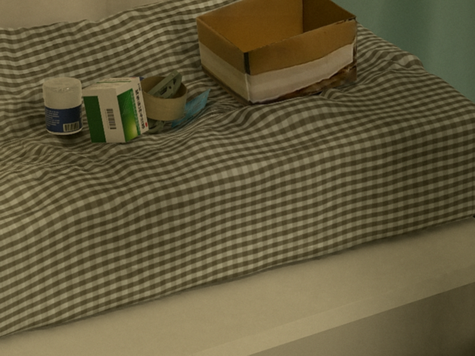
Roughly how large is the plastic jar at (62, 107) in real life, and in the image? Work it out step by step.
Physical size: about 9.6 cm
Edge pixels: (62, 77), (63, 134)
Size in the image = sqrt((63 - 62)^2 + (134 - 77)^2) = 57 px
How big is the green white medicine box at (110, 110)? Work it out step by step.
Physical size: about 9.5 cm
Edge pixels: (86, 115), (144, 105)
Size in the image = sqrt((144 - 86)^2 + (115 - 105)^2) = 59 px
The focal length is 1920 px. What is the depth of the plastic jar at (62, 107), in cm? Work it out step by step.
Depth = focal length * physical size / size in the image = 1920 * 9.6 / 57 = 323.4 cm
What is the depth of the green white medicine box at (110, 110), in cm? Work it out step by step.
Depth = focal length * physical size / size in the image = 1920 * 9.5 / 59 = 309.2 cm
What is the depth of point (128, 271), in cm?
293.8
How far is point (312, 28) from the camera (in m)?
3.328
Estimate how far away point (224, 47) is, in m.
3.174
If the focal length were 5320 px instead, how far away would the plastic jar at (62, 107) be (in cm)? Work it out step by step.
Depth = focal length * physical size / size in the image = 5320 * 9.6 / 57 = 896.0 cm
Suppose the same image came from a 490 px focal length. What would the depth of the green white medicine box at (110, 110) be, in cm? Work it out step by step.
Depth = focal length * physical size / size in the image = 490 * 9.5 / 59 = 78.9 cm
